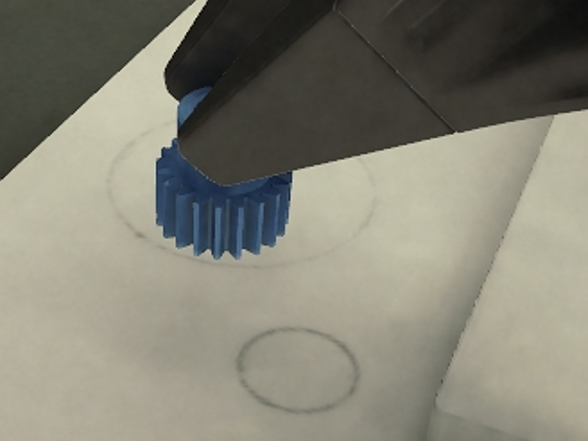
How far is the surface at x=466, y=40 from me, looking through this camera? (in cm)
15.7
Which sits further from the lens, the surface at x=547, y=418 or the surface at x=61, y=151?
surface at x=61, y=151
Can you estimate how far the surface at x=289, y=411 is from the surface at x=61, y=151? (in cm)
9.8
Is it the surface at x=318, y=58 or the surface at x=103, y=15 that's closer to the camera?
surface at x=318, y=58
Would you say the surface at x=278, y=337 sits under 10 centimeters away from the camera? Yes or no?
No.
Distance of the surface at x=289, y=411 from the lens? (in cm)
21.7
